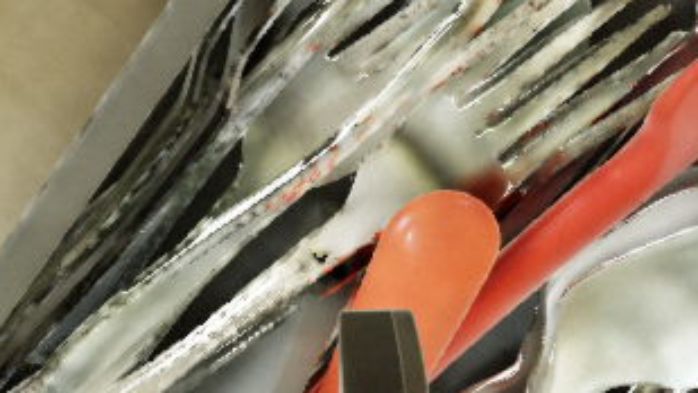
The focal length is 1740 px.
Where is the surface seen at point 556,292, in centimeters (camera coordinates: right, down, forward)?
(4.2, 2.0, 35.6)

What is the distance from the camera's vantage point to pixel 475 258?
323 mm

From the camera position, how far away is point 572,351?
0.35 meters

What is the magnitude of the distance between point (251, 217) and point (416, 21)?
0.154ft

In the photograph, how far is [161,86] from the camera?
0.29 m

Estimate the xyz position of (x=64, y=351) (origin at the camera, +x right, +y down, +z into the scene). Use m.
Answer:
(-0.055, 0.030, 0.335)

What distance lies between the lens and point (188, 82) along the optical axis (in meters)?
0.31

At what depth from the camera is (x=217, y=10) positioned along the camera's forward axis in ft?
0.95

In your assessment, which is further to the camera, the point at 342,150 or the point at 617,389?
the point at 617,389

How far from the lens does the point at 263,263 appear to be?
35.9 cm

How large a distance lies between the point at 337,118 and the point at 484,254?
3.9 centimetres

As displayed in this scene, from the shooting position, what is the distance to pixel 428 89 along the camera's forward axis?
32.6 cm

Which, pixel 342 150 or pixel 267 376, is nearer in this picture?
pixel 342 150

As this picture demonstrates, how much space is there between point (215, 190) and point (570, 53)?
78 millimetres

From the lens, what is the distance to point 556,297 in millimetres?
357

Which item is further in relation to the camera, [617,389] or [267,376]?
[617,389]

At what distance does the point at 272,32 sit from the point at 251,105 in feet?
0.05

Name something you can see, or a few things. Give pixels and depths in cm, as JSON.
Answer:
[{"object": "orange utensil", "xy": [446, 251], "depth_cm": 32.1}, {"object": "fork", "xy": [434, 152], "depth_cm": 33.5}]
